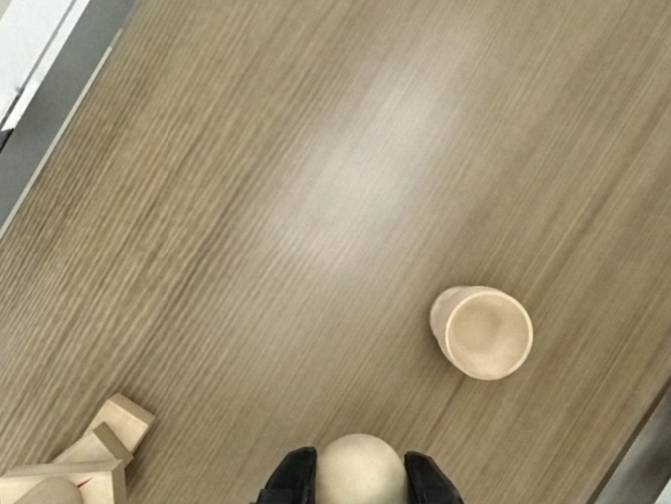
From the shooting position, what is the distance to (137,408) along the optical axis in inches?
11.66

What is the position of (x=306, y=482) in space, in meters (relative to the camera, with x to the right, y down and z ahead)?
(-0.011, 0.086, 0.172)

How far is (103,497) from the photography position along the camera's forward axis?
0.26 m

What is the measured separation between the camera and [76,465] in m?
0.27

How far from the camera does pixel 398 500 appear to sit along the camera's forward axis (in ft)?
0.58

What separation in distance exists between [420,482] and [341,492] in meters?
0.03

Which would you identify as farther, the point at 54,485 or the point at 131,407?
the point at 131,407

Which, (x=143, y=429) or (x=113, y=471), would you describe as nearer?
(x=113, y=471)

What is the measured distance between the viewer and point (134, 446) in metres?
0.29

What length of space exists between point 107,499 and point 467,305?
22.6 centimetres

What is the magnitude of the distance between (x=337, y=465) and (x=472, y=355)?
113mm

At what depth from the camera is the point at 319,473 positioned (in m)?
0.18

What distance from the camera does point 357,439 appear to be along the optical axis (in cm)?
19.1

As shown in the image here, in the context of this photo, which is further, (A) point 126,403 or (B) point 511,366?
(A) point 126,403

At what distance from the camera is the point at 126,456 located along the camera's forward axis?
281 mm

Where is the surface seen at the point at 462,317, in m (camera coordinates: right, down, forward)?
(0.073, 0.038, 0.265)
